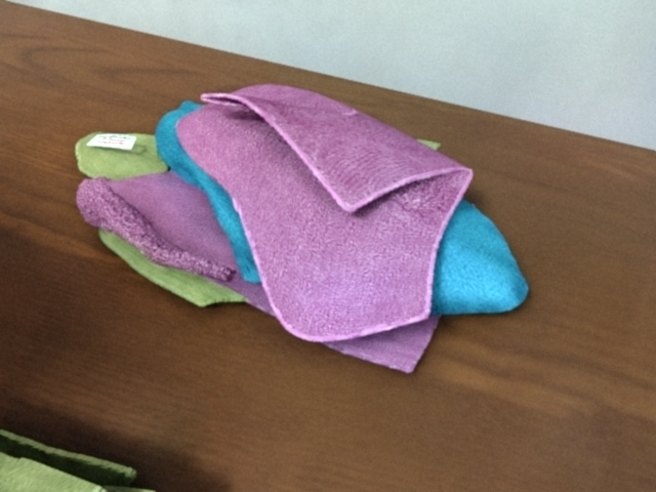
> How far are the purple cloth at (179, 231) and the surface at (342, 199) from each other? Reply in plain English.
That's roughly 5 inches.
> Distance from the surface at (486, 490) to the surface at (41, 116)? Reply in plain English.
About 20 inches.
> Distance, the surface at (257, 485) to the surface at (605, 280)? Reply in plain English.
Somewhere around 12 inches.
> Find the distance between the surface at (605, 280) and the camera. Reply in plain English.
The surface at (605, 280) sits about 16 inches away.
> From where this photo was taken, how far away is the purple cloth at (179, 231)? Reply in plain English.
Approximately 14 inches.
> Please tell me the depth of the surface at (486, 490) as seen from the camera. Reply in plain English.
About 11 inches from the camera.
